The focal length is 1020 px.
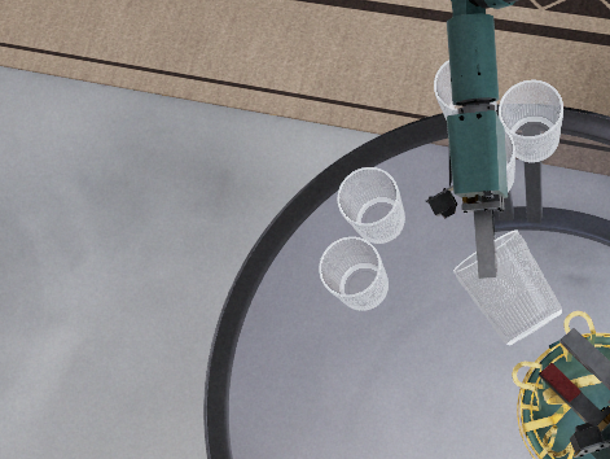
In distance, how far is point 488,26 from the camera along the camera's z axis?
1.016 meters

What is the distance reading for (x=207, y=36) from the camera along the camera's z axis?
6.800 feet

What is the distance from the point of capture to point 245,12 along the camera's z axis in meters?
2.069

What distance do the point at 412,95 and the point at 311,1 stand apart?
0.294 metres

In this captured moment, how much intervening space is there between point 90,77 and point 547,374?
138.6 cm

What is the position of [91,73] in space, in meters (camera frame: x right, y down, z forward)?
(-0.433, -0.314, 2.115)

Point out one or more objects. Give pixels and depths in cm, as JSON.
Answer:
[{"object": "clear glass tumbler", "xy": [345, 261], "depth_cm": 134.3}, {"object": "gold cup rack", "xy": [552, 432], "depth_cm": 108.4}]

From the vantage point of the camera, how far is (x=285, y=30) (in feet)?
6.670

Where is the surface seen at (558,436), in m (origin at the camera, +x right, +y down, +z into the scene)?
(0.315, 0.255, 1.235)

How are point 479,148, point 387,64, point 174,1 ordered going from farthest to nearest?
point 174,1 > point 387,64 > point 479,148

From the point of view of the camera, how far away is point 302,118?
196.2 cm

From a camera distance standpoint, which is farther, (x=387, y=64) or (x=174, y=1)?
(x=174, y=1)

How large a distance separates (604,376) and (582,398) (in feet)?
0.327

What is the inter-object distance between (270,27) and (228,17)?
0.093 meters

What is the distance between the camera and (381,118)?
1921mm

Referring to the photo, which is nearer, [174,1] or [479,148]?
[479,148]

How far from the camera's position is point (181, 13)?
2106mm

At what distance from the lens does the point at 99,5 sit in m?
2.163
